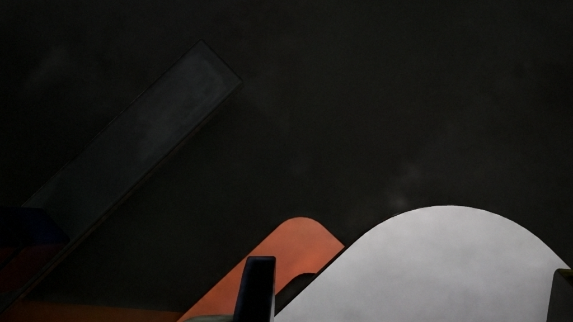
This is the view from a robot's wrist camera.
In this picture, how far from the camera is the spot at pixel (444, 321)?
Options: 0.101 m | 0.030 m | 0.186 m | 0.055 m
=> 0.186 m
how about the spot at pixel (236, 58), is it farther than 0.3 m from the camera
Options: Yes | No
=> Yes
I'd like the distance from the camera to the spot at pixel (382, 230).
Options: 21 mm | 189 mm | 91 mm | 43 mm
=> 189 mm
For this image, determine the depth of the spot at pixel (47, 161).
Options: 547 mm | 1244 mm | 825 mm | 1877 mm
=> 825 mm
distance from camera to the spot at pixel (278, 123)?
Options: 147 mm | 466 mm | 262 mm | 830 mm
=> 830 mm
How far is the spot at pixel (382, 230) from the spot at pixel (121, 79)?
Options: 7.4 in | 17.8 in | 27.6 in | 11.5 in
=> 27.6 in
